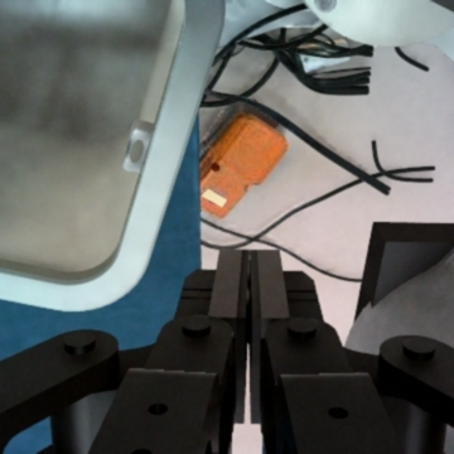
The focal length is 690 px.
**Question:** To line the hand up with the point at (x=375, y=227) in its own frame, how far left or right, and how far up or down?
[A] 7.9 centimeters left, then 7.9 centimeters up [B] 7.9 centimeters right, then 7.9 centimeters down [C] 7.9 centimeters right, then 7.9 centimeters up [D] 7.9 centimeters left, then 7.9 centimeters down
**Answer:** [B] 7.9 centimeters right, then 7.9 centimeters down

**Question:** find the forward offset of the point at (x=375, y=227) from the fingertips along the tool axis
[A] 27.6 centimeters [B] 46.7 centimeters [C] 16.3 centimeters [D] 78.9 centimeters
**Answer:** [A] 27.6 centimeters

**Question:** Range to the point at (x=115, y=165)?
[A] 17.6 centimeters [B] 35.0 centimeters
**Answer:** [B] 35.0 centimeters

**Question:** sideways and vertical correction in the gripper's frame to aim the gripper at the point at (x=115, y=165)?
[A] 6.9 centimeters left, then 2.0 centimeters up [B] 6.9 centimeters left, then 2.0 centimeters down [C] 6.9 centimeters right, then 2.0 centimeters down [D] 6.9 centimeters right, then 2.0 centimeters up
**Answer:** [B] 6.9 centimeters left, then 2.0 centimeters down

